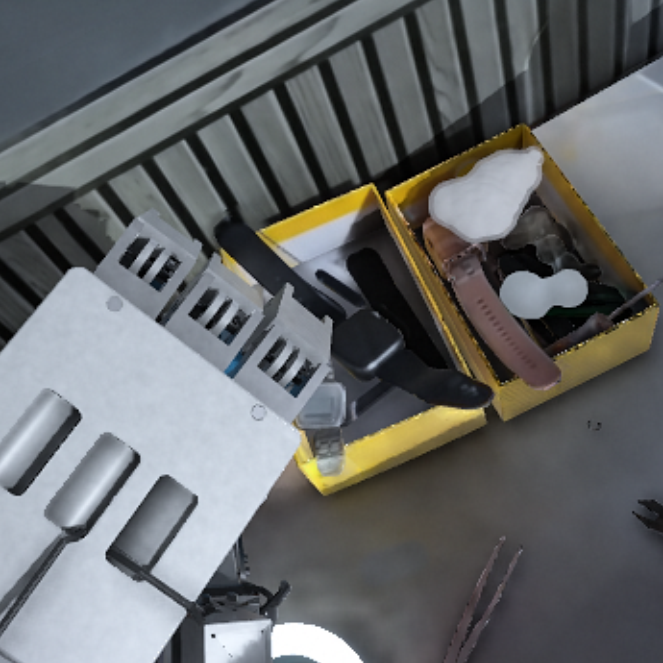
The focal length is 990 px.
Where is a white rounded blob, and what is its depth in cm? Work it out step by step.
Location: (496, 179)
Edge pixels: (444, 226), (541, 168)
Size in pixels = sqrt((541 - 444)^2 + (226 - 168)^2) = 113 px
Actual size ≈ 6.7 cm
Depth = focal length * actual size / size in pixels = 990 * 6.7 / 113 = 58.7 cm
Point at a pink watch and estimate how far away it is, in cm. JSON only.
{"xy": [527, 362], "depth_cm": 51.1}
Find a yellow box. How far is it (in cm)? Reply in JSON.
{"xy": [335, 235], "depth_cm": 61.4}
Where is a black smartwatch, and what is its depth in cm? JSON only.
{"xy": [358, 337], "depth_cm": 57.0}
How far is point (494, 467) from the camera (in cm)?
54.2
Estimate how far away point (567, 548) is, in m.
0.514
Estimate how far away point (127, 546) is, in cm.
33.3
